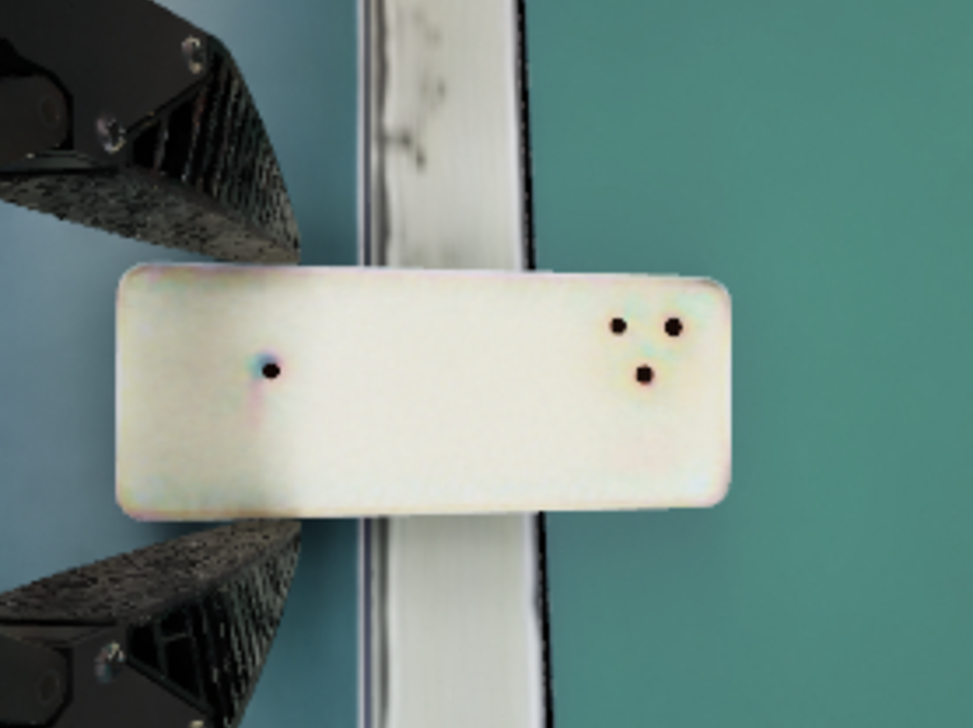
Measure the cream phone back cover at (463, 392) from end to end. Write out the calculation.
Actual span ≈ 12.1 cm
Opposite edges: (115, 392), (730, 392)
Apparent span = 730 − 115 = 615 px
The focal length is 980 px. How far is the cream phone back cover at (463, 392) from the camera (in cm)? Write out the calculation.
Depth = focal length × actual span ÷ apparent span = 980 × 12.1 ÷ 615 = 19.3 cm
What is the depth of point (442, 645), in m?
0.218
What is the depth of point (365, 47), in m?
0.245
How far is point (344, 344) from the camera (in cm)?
19.4
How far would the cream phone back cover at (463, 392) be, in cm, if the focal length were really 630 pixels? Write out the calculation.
Depth = focal length × actual span ÷ apparent span = 630 × 12.1 ÷ 615 = 12.4 cm
